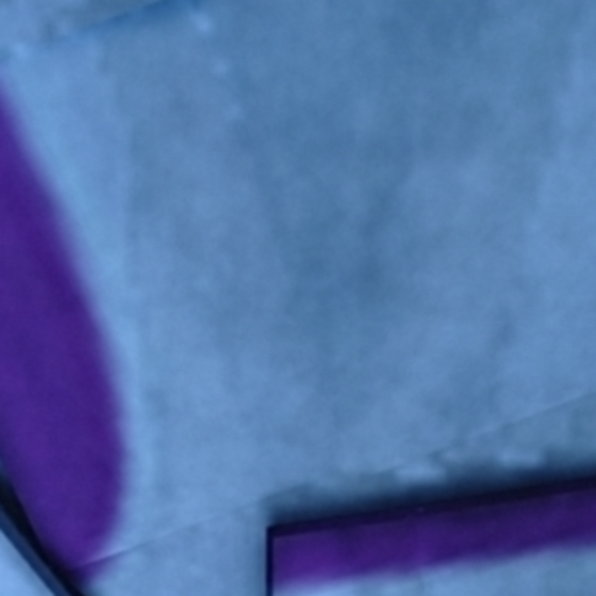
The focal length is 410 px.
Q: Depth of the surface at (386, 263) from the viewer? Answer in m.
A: 0.075 meters
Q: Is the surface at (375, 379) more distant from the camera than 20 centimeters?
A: no
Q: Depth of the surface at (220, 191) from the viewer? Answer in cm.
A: 6.8 centimeters
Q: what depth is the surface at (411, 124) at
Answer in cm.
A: 7.3 centimeters
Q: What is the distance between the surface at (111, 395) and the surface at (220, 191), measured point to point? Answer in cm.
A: 3.9 centimeters
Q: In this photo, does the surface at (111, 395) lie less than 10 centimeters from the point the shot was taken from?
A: yes
